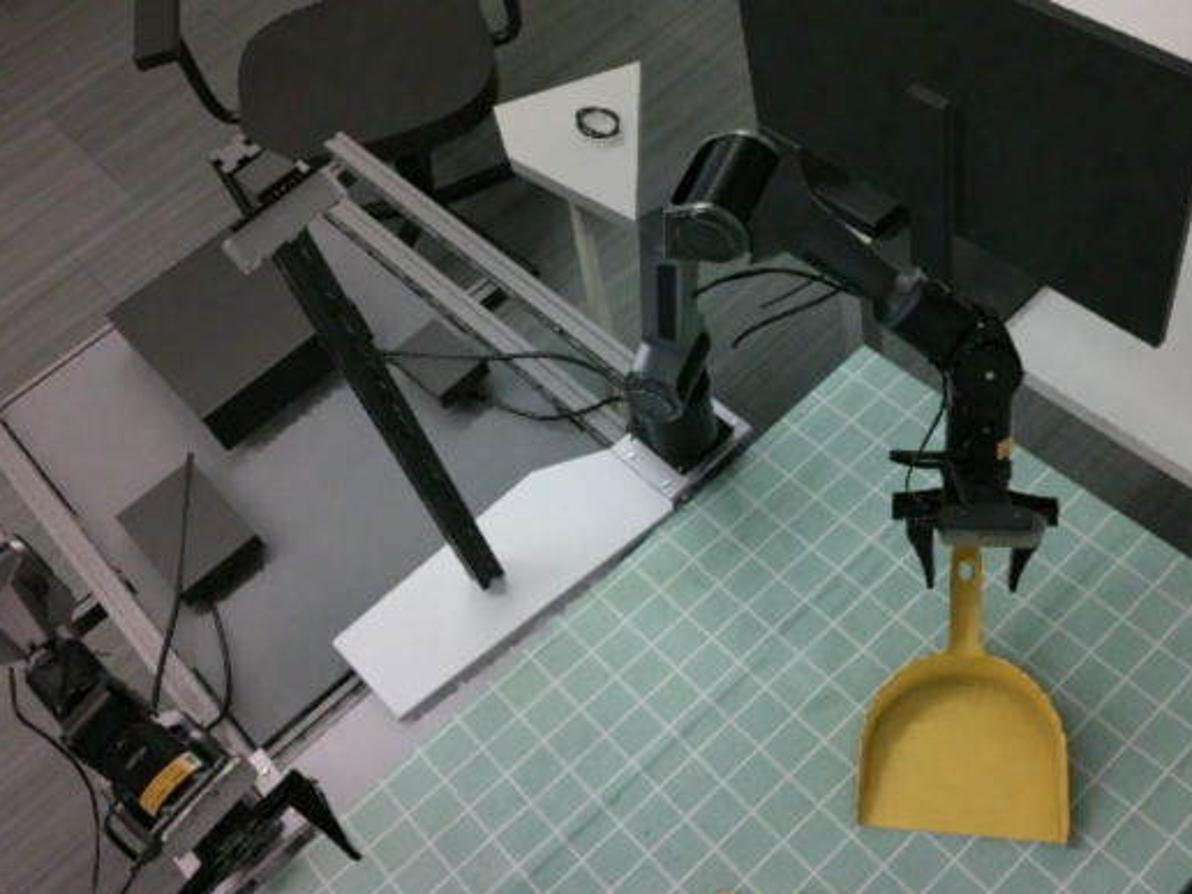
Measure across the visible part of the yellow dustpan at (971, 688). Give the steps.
Actual size: about 22.9 cm
Edges: (960, 833), (981, 579)
Size in the image = sqrt((981 - 960)^2 + (833 - 579)^2) = 255 px
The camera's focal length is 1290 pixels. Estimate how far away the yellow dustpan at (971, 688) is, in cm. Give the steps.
Depth = focal length * actual size / size in the image = 1290 * 22.9 / 255 = 115.8 cm
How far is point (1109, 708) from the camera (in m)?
1.177
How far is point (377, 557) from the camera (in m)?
1.442
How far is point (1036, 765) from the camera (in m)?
1.154
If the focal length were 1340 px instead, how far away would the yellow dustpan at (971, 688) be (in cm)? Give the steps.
Depth = focal length * actual size / size in the image = 1340 * 22.9 / 255 = 120.3 cm
